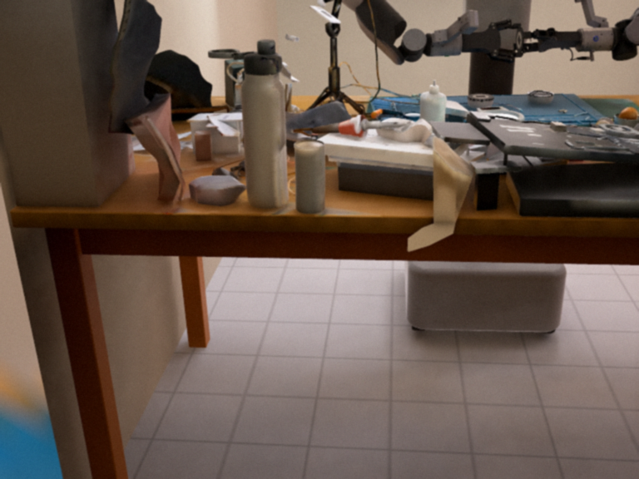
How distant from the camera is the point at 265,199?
4.142 feet

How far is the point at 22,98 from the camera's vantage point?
123.4 centimetres

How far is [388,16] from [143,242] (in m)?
0.890

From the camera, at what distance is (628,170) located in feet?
4.320

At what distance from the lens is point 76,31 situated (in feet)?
3.903

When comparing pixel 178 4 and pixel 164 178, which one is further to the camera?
pixel 178 4

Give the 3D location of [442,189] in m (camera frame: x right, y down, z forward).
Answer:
(0.200, -0.082, 1.199)

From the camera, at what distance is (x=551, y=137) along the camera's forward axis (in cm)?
128.9

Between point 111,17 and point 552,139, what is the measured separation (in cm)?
81.9

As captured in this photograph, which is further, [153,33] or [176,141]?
[176,141]

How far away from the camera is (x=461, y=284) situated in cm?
222.7

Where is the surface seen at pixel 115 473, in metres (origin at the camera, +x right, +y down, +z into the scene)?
(-0.437, 0.501, 1.577)

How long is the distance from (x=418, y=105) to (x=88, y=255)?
939mm

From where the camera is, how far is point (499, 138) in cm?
124.0

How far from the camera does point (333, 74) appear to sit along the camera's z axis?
5.653 ft

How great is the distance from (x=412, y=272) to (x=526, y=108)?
0.633m

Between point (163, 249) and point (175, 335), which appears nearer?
point (163, 249)
